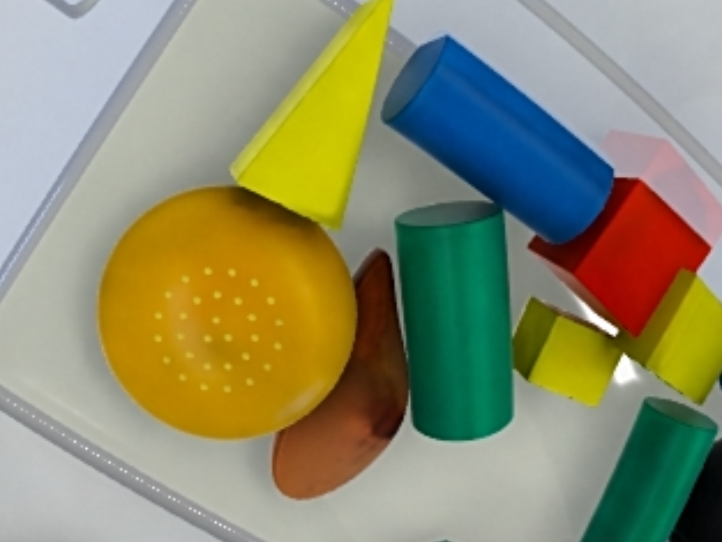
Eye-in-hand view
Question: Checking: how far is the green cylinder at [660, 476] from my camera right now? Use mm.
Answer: Maybe 233 millimetres.

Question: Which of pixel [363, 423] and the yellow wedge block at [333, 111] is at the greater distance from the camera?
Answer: That would be pixel [363, 423].

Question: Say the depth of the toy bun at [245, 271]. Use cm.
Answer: Around 18.7 centimetres.

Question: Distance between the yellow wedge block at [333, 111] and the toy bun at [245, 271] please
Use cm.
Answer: Close to 4.5 centimetres.

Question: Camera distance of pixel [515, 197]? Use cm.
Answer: Looks like 19.9 centimetres.

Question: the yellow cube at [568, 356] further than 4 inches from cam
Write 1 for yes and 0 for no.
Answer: 1

